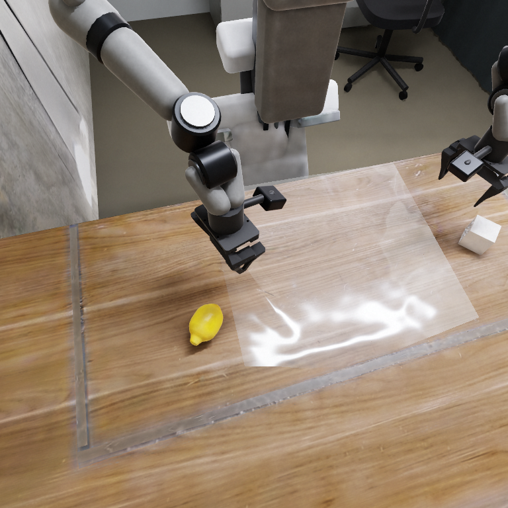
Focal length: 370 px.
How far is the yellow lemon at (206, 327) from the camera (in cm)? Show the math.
Actual size ≈ 6.8 cm
Opposite edges: (206, 304), (206, 341)
Size in pixels = 341 - 304 = 37 px
Depth = focal length * actual size / size in pixels = 370 * 6.8 / 37 = 68.0 cm
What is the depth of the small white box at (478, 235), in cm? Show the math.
Actual size ≈ 7.4 cm
Opposite edges: (472, 250), (487, 219)
Size in pixels = sqrt((487 - 472)^2 + (250 - 219)^2) = 34 px
Depth = focal length * actual size / size in pixels = 370 * 7.4 / 34 = 80.5 cm
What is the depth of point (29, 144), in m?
1.240
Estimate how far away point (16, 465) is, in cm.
60.2
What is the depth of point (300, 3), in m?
0.675
